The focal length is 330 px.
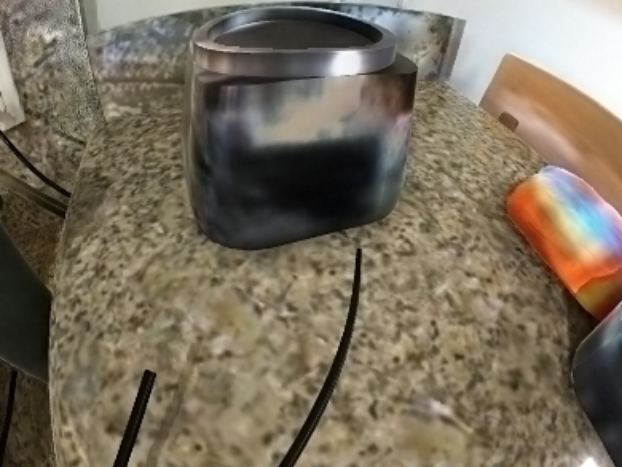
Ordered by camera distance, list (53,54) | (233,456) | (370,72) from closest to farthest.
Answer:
(233,456)
(370,72)
(53,54)

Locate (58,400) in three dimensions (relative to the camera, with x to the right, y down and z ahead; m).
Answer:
(-0.142, 0.089, 0.125)

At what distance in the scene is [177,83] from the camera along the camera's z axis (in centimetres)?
31.8

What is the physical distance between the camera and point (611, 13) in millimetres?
405

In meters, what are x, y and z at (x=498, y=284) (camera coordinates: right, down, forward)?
(0.124, 0.034, 0.190)

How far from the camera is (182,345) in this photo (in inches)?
6.18

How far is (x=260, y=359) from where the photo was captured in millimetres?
155

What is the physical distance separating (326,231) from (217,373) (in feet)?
0.360

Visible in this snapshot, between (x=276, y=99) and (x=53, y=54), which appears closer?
(x=276, y=99)

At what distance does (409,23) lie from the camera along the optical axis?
0.350 metres

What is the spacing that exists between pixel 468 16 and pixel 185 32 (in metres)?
0.397

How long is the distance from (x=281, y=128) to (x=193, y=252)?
99mm

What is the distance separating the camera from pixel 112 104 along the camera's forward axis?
0.301m

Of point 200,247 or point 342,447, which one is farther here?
point 200,247

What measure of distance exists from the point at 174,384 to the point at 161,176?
0.561ft

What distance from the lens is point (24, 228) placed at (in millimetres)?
343

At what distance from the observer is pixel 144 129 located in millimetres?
300
